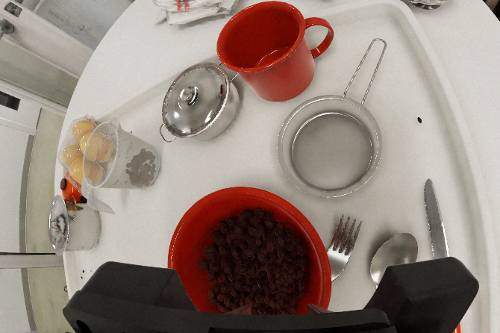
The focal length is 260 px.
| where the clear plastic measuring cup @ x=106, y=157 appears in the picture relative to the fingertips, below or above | above |
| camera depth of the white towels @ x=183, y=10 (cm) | 33.5 |
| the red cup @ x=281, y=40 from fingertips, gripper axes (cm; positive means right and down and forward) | (0.5, -18.4, 21.5) |
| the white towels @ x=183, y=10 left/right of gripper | left |
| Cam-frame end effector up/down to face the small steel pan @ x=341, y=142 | up |
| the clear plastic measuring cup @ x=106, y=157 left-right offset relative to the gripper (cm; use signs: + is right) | -24.1 |
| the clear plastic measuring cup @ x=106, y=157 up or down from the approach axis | up |
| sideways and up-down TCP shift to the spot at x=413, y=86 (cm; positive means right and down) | (14.8, -13.6) |
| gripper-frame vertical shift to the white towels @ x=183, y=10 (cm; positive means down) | -26.2 |
